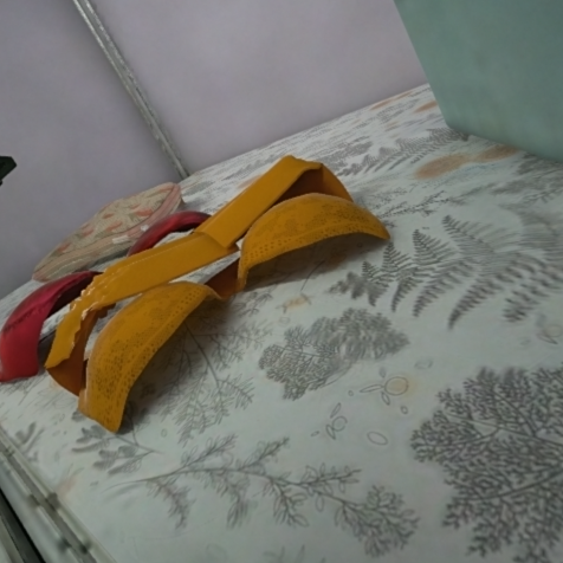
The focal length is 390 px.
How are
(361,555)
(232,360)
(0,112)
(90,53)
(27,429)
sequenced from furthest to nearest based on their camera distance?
(90,53) > (0,112) > (27,429) > (232,360) > (361,555)

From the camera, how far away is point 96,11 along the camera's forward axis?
94.5cm

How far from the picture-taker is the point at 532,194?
0.21 m

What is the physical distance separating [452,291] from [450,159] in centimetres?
18.0

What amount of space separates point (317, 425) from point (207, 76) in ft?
3.06

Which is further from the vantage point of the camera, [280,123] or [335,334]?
[280,123]

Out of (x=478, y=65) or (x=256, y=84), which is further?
(x=256, y=84)

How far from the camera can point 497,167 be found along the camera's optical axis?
263 mm

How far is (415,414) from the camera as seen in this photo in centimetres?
13.5

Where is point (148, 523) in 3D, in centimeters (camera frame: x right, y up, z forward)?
(-5.0, -9.1, 14.8)

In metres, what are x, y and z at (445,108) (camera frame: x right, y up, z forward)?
(0.150, 0.159, 0.354)

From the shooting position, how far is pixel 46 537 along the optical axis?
0.610 ft

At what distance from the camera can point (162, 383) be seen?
22.6cm

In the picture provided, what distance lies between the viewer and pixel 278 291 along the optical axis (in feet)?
0.84

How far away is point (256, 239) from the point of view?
25.1cm

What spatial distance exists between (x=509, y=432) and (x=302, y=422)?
7.1 centimetres

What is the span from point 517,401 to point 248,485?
95 mm
